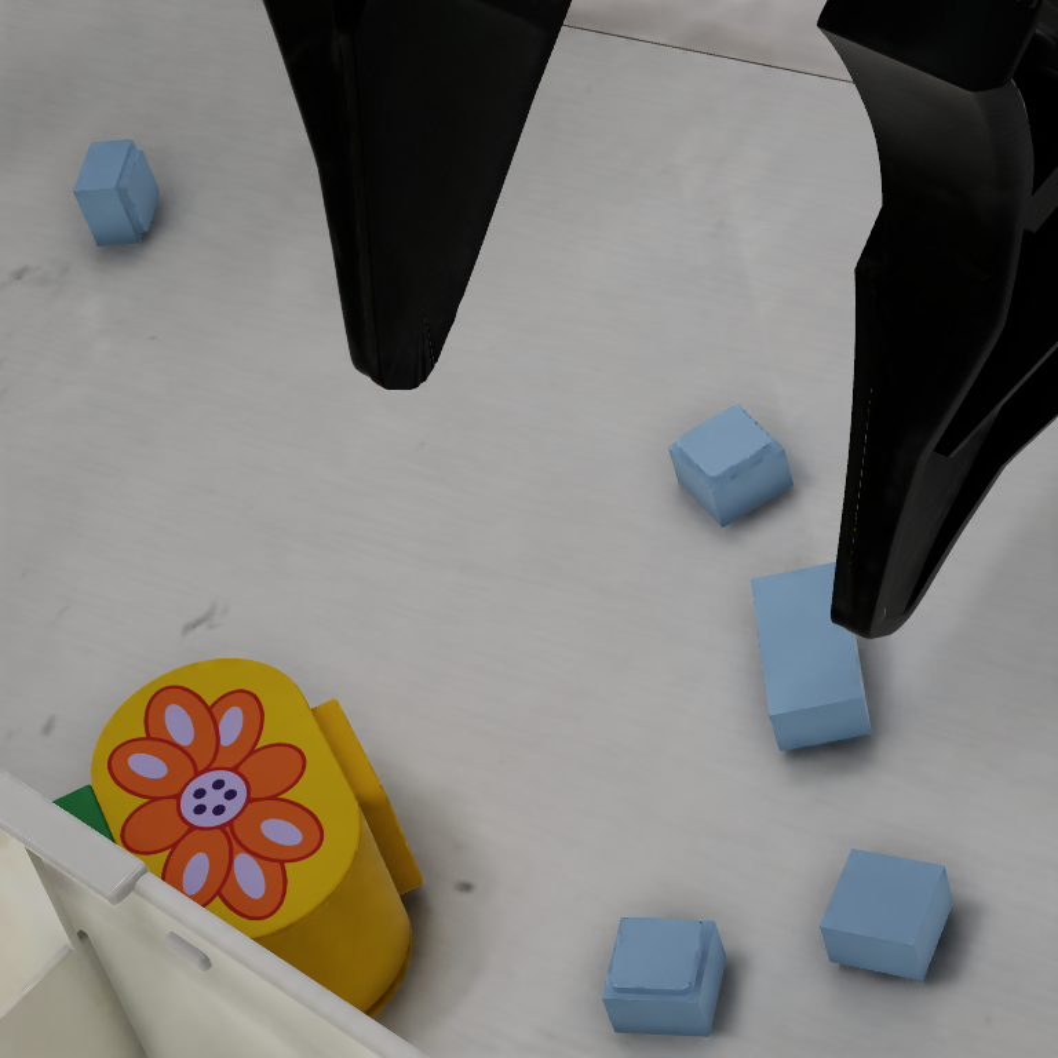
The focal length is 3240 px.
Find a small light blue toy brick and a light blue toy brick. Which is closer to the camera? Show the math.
Small light blue toy brick: pixel (736, 456), depth ≈ 58.8 cm
Light blue toy brick: pixel (879, 911), depth ≈ 51.1 cm
Comparison: 51.1 < 58.8
Closer to the camera: light blue toy brick
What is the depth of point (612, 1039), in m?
0.520
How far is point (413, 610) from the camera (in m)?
0.597
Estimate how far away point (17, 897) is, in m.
0.472
